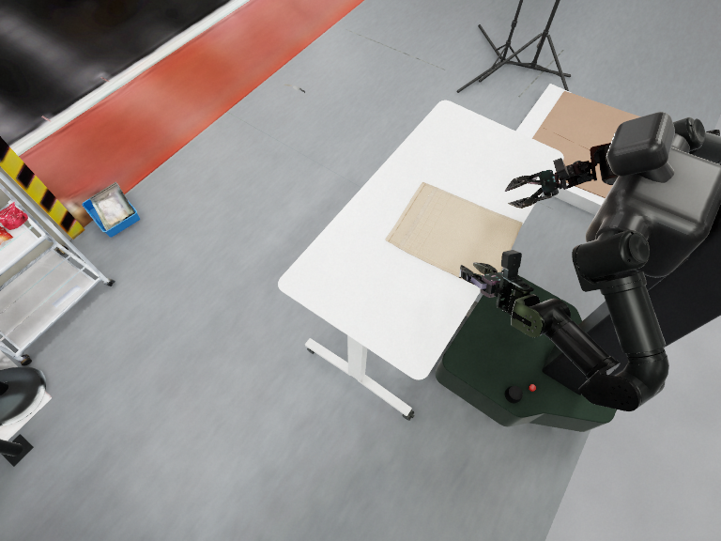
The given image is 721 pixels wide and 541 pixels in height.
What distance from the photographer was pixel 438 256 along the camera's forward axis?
1602 mm

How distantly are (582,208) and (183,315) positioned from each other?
7.864 feet

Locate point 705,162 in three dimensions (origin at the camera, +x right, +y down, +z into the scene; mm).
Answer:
(815, -254, 1050)

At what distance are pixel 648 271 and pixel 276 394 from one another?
1640 millimetres

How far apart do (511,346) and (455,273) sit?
578 millimetres

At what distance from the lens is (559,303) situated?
117.2cm

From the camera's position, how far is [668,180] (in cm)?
102.6

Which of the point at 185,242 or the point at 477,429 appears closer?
the point at 477,429

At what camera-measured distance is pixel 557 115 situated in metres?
2.98

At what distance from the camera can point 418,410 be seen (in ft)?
6.92

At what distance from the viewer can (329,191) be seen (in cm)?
277.8

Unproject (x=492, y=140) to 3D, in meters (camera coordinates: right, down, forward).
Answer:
(0.567, -0.559, 1.908)

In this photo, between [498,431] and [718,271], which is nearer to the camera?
[718,271]

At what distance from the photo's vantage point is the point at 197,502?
1.91 meters

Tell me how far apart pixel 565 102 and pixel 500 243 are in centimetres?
197.4

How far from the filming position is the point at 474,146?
1887 mm
